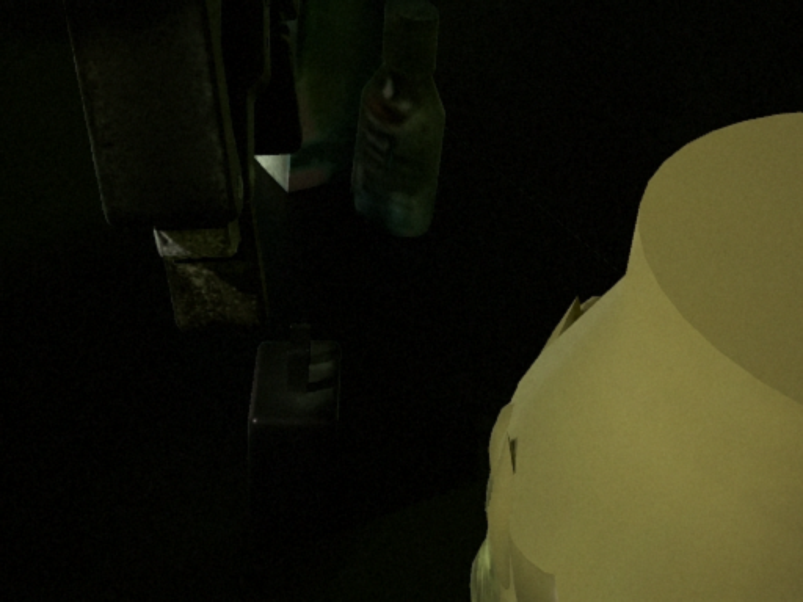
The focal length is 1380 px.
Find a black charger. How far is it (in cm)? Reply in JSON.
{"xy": [301, 438], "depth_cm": 38.5}
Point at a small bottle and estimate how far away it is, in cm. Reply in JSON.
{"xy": [388, 140], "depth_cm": 52.4}
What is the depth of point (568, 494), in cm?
22.0
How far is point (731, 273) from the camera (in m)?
0.207
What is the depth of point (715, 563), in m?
0.198
